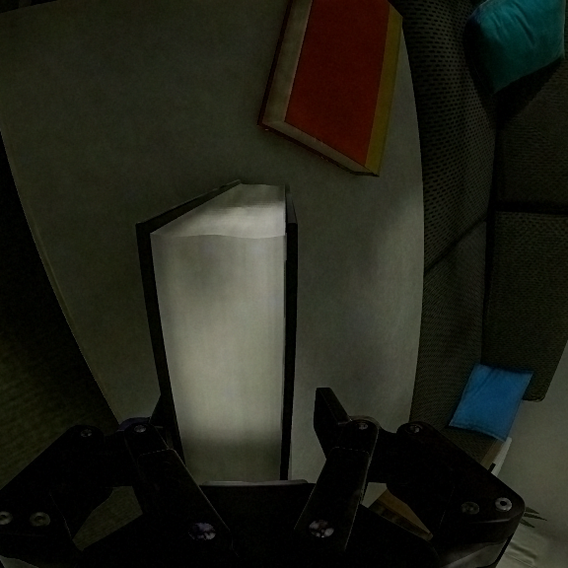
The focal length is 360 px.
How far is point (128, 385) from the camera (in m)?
0.32
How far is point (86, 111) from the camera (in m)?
0.24
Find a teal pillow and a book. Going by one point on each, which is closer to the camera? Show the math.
Teal pillow: pixel (498, 48), depth ≈ 49.7 cm
Book: pixel (239, 288), depth ≈ 11.0 cm
Depths: 11.0 < 49.7
Answer: book
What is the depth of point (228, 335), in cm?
11.6
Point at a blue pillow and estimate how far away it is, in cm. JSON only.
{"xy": [503, 393], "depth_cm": 99.9}
